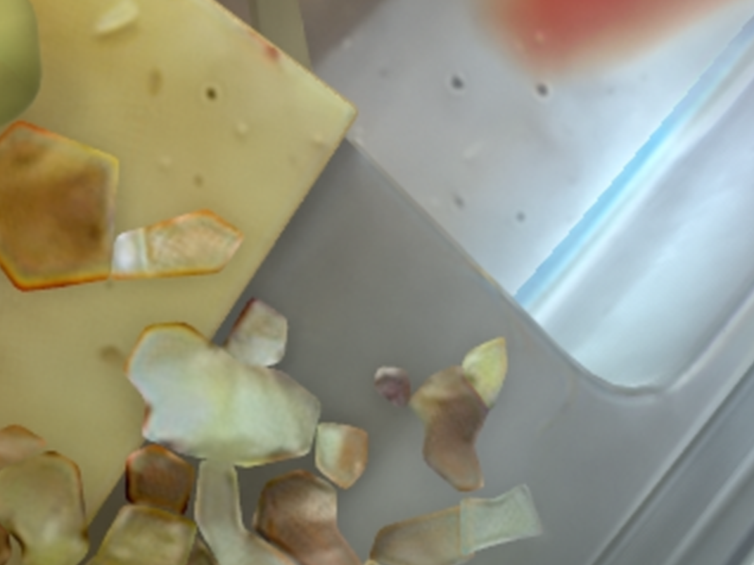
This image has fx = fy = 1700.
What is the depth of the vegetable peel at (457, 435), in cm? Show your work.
Physical size ≈ 5.6 cm
Opposite edges: (438, 370), (473, 490)
Size in the image = sqrt((473 - 438)^2 + (490 - 370)^2) = 125 px
Distance = focal length * physical size / size in the image = 1700 * 5.6 / 125 = 76.2 cm
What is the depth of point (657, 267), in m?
0.971
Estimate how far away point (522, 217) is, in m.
1.080
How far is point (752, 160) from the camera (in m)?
0.983
